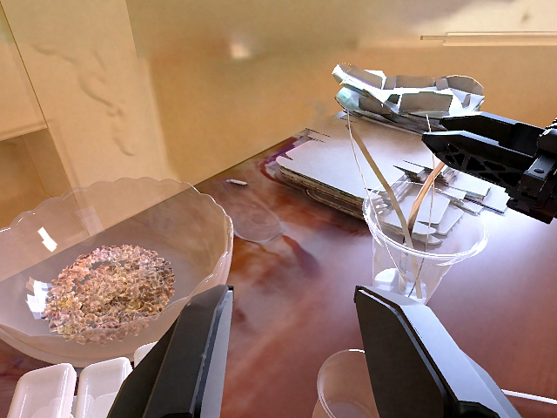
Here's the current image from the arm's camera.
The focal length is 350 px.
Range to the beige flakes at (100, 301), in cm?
30.8
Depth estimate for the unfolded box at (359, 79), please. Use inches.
27.6
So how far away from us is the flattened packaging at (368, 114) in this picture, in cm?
64.8
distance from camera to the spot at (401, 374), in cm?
7.2
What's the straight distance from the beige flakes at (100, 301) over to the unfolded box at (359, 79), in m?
0.609
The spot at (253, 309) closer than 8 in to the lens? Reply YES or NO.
NO
